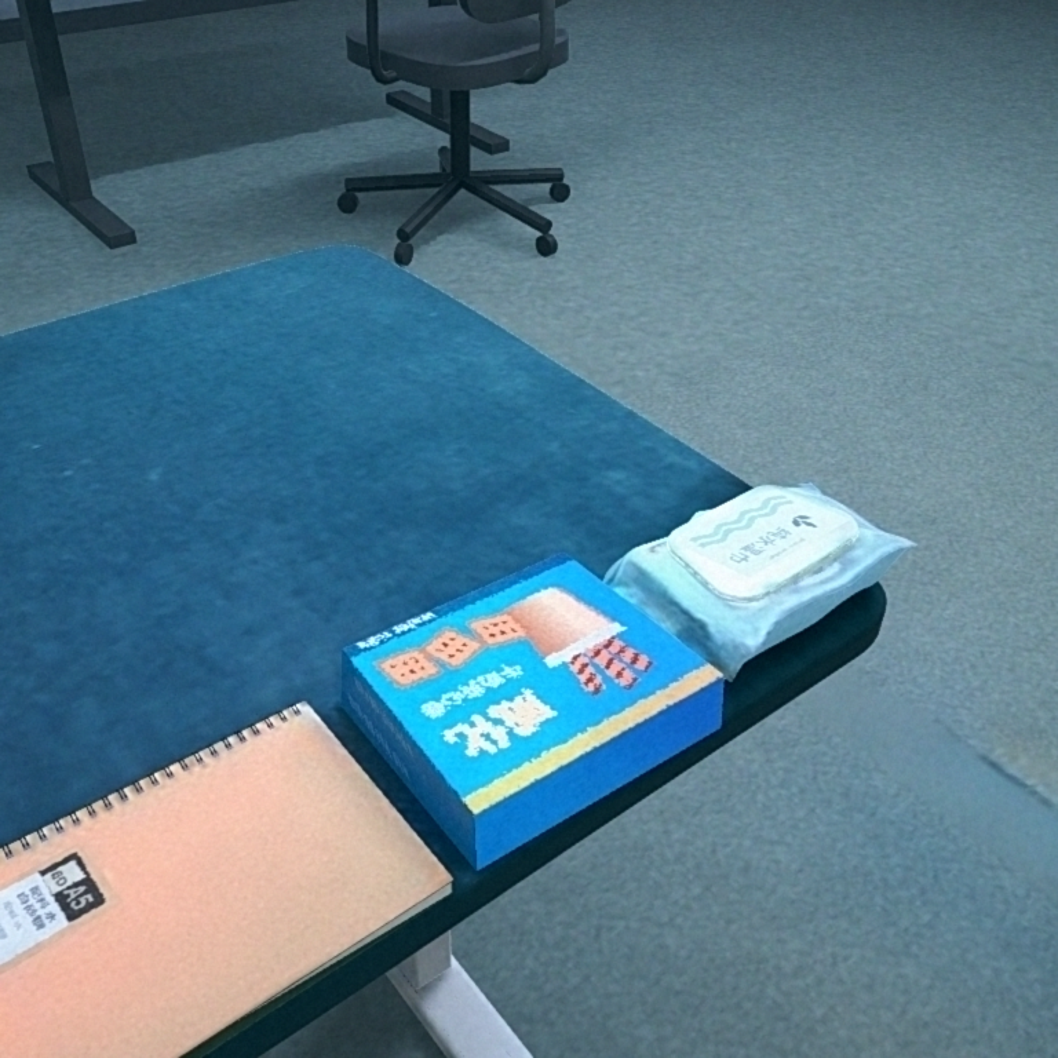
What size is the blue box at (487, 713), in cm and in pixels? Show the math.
True size ~ 17.0 cm
Endpoints: (394, 769), (650, 618)
Size in the image = sqrt((650 - 394)**2 + (769 - 618)**2) = 297 px
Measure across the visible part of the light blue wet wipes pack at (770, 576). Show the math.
True size ~ 9.5 cm
Endpoints: (722, 505), (805, 627)
Size in the image = sqrt((805 - 722)**2 + (627 - 505)**2) = 148 px
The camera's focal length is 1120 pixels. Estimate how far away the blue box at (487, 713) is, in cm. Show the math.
Depth = focal length * true size / size in the image = 1120 * 17.0 / 297 = 64.1 cm
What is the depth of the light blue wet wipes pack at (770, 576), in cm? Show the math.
Depth = focal length * true size / size in the image = 1120 * 9.5 / 148 = 71.9 cm
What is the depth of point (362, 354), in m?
0.988
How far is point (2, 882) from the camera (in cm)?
54.8
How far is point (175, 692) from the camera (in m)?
0.665
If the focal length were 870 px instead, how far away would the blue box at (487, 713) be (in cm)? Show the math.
Depth = focal length * true size / size in the image = 870 * 17.0 / 297 = 49.8 cm
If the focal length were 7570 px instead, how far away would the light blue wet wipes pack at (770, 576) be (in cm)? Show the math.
Depth = focal length * true size / size in the image = 7570 * 9.5 / 148 = 485.9 cm
